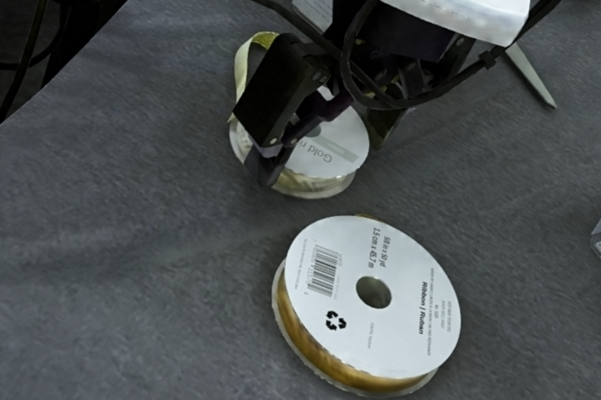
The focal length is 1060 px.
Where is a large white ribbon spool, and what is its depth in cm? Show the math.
Pixel: (312, 278)
Edge pixels: (290, 246), (438, 366)
Apparent size = √((438 - 290)² + (366 - 246)²) = 191 px
True size ≈ 9.7 cm
Depth = focal length · true size / apparent size = 1060 · 9.7 / 191 = 53.8 cm
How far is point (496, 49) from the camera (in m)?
0.616
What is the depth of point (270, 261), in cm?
57.7
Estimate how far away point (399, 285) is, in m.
0.567
